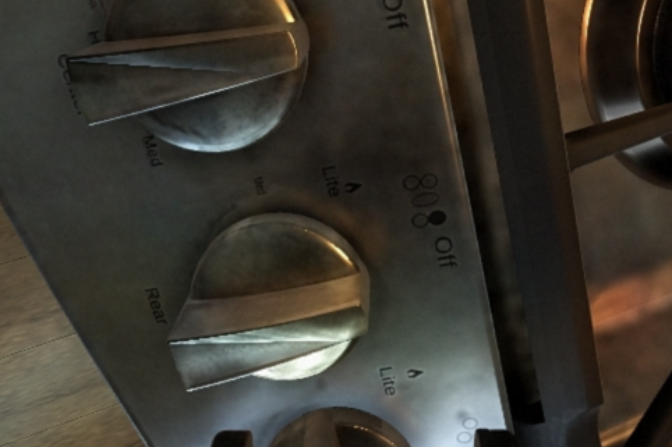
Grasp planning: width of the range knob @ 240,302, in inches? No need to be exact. 2 inches.
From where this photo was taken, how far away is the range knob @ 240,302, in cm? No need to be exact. 20 centimeters.
